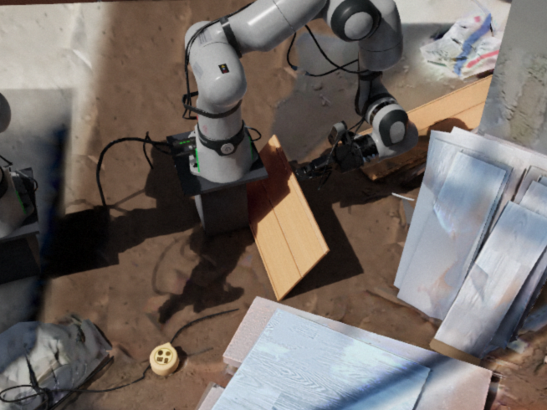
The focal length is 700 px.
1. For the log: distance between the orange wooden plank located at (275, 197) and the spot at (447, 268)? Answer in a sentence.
That's roughly 0.51 m.
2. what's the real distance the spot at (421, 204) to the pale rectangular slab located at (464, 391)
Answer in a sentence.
My estimate is 0.49 m.
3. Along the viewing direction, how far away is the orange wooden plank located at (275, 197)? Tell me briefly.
About 1.98 m.
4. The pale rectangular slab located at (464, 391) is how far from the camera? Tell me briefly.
About 1.59 m.
